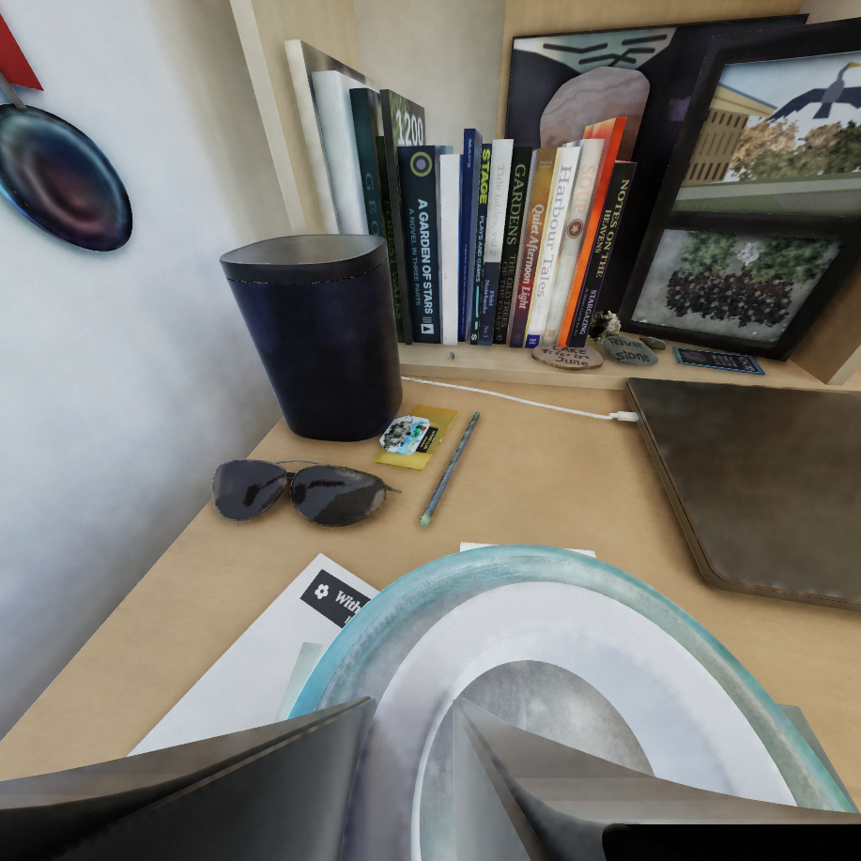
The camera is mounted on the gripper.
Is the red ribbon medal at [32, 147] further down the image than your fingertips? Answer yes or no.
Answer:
No.
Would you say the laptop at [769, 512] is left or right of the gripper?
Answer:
For the laptop at [769, 512], it's right.
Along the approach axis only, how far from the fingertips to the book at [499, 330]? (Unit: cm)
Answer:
Approx. 39.6 centimetres.
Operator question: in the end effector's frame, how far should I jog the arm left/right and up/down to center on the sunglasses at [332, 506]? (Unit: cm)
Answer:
To center the sunglasses at [332, 506] on the tool axis, the gripper moves 7.9 centimetres to the left and 1.2 centimetres down.
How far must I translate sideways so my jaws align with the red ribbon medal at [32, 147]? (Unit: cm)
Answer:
Just about 26.4 centimetres to the left.
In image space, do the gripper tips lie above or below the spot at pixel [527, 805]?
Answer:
In the photo, the gripper tips are above the spot at pixel [527, 805].
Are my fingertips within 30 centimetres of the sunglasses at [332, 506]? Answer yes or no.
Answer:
yes
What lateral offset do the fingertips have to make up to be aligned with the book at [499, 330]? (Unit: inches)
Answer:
Roughly 3.3 inches to the right for the book at [499, 330].
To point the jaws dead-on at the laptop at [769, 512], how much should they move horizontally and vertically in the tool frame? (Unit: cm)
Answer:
To line the gripper up with the laptop at [769, 512] in its own frame, it should move 24.2 centimetres to the right and 1.1 centimetres down.
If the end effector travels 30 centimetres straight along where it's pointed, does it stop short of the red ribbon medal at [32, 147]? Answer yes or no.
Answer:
no
